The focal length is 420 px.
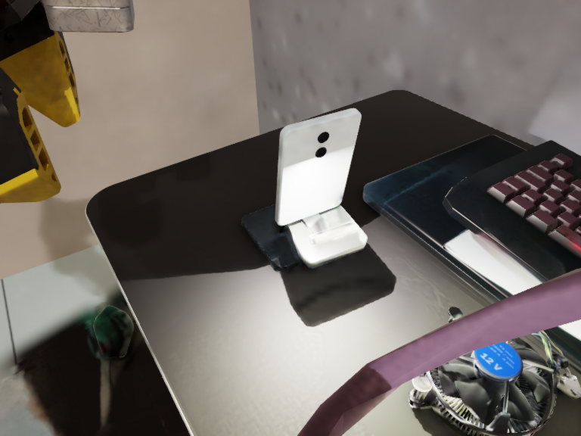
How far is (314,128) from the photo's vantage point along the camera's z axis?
33.4 centimetres

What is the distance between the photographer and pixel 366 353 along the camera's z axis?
37.7cm

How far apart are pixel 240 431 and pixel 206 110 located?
4.493 ft

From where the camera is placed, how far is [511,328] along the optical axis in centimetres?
6.7

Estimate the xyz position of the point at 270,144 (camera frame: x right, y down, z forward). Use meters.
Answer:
(-0.032, -0.117, 0.667)

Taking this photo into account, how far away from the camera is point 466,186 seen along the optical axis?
44.7 centimetres

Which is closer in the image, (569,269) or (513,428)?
(513,428)

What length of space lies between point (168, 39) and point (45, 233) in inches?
31.22

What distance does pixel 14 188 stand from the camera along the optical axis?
0.214 m

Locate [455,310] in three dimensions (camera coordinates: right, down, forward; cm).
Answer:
(14.2, 8.0, 36.4)

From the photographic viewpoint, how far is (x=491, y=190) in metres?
0.434

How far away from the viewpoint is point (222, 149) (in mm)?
658

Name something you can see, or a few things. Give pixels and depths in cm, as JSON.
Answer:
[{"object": "phone stand", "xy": [312, 240], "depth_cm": 39.3}, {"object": "mobile phone", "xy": [312, 151], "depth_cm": 35.3}]

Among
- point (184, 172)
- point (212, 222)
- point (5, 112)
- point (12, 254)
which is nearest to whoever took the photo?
point (5, 112)

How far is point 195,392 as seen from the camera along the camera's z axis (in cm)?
35.2

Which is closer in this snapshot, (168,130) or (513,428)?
(513,428)

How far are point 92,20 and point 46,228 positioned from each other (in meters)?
1.472

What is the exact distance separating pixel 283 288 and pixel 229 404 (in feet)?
0.424
